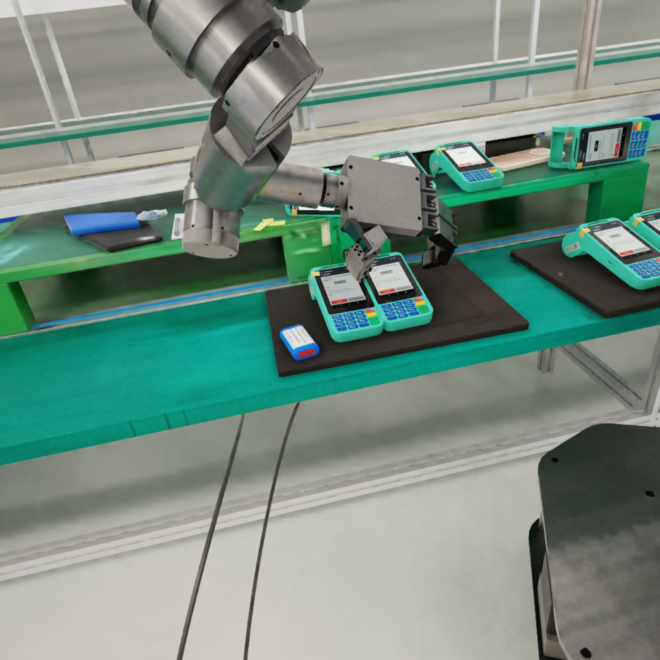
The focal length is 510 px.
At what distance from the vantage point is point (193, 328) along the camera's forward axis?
803 millimetres

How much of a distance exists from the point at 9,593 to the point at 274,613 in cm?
67.0

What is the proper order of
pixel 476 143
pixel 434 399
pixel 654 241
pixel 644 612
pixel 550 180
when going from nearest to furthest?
pixel 644 612 < pixel 654 241 < pixel 550 180 < pixel 476 143 < pixel 434 399

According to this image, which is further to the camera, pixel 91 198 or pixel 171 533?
pixel 171 533

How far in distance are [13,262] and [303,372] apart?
0.54 metres

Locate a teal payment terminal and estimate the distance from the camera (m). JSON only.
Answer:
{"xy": [624, 136], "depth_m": 0.930}

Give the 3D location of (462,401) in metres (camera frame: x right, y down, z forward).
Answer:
(0.439, 0.236, 1.673)

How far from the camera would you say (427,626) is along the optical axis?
1.06m

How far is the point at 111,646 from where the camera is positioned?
109.6 centimetres

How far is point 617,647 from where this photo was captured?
617 mm

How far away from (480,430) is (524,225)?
728mm

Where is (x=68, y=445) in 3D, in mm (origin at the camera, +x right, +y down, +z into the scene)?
(-318, 141, 615)

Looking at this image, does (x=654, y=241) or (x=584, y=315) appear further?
(x=654, y=241)

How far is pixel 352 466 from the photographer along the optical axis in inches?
58.03

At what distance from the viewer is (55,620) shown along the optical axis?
3.807ft

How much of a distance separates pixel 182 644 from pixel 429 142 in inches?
37.34

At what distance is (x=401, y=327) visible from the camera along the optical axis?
0.71 m

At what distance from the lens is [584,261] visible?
83.6cm
